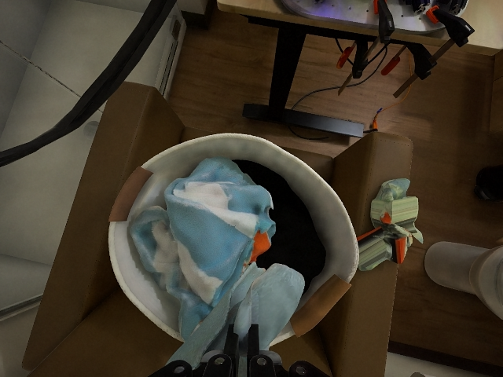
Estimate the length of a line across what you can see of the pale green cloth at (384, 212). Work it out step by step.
Actual span: about 16.6 cm
Endpoints: (381, 184), (391, 261)
Apparent span = sqrt((391 - 381)^2 + (261 - 184)^2) = 78 px
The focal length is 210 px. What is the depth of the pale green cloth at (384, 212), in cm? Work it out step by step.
Distance = focal length * actual span / apparent span = 210 * 16.6 / 78 = 44.7 cm
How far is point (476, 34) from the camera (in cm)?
49.5
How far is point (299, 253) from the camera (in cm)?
44.6
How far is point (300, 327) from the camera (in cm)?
37.0
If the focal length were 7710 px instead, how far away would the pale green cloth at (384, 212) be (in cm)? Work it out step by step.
Distance = focal length * actual span / apparent span = 7710 * 16.6 / 78 = 1640.8 cm
